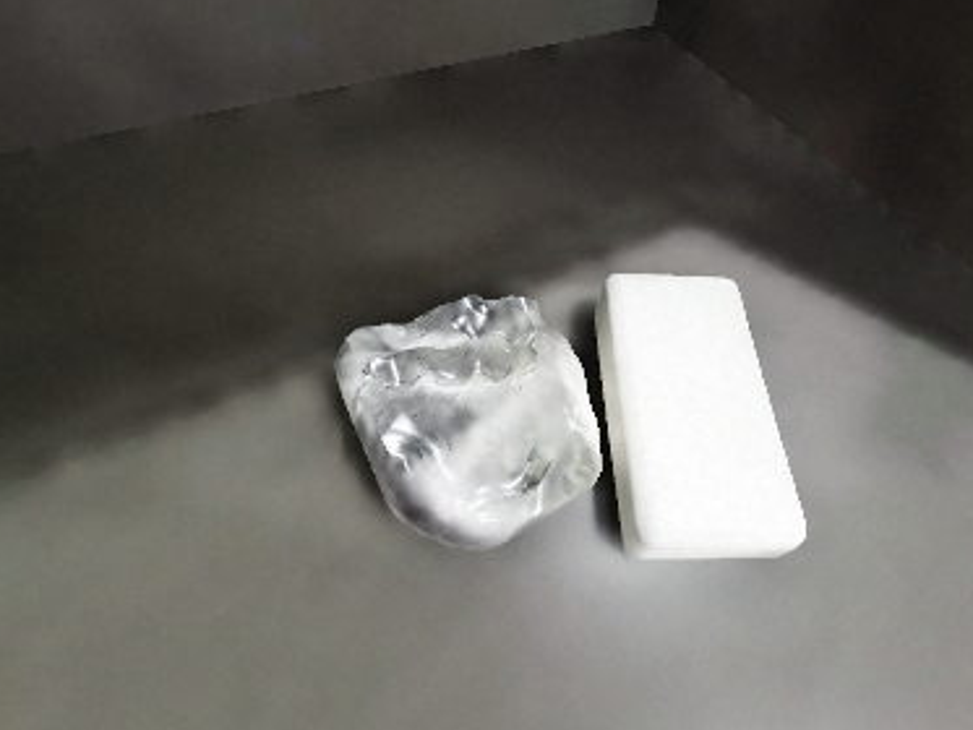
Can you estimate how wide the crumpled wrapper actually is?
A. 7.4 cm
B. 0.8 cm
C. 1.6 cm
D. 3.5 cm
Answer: D.
